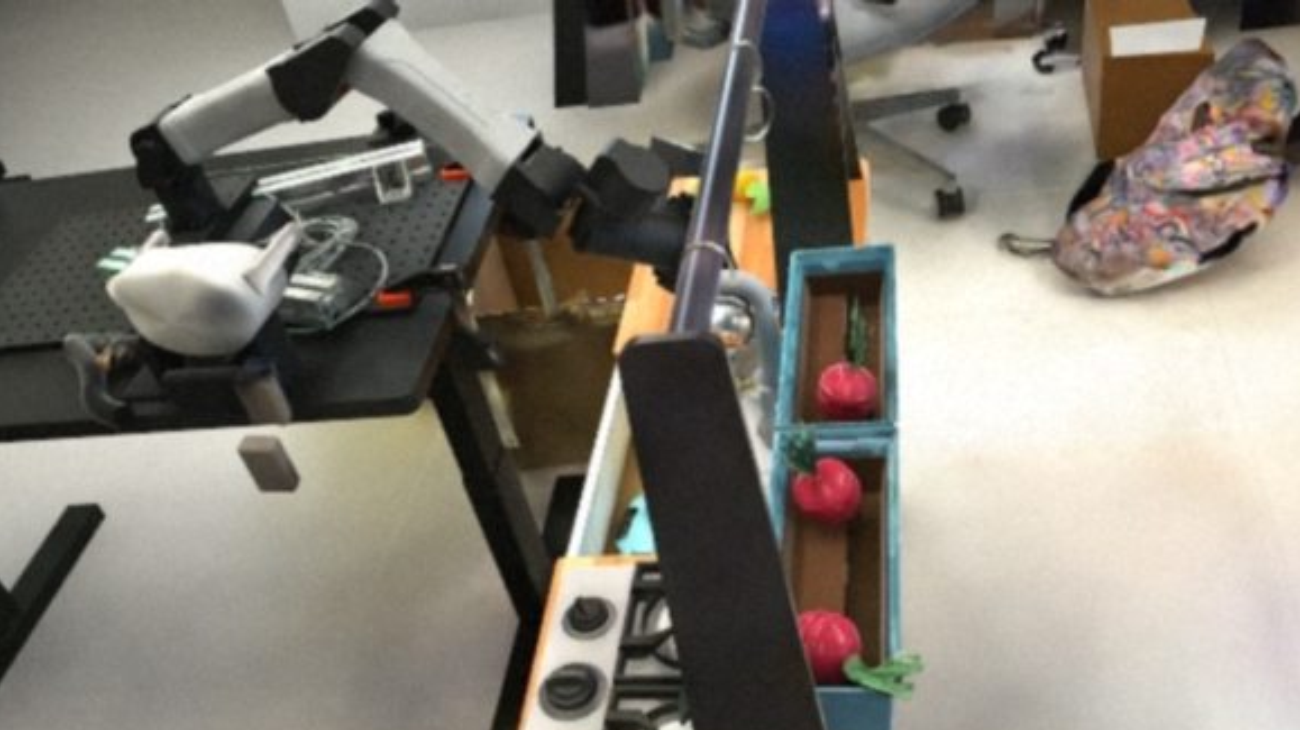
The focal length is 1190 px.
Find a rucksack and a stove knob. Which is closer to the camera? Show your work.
Rucksack: pixel (1103, 239), depth ≈ 216.6 cm
Stove knob: pixel (569, 686), depth ≈ 100.8 cm
Depths: 100.8 < 216.6
Closer to the camera: stove knob
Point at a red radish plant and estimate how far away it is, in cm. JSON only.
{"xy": [840, 643], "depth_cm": 81.2}
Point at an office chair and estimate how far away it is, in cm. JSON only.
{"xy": [950, 120], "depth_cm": 273.5}
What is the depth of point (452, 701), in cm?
180.4
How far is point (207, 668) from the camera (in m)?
1.97
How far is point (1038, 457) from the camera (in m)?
1.93
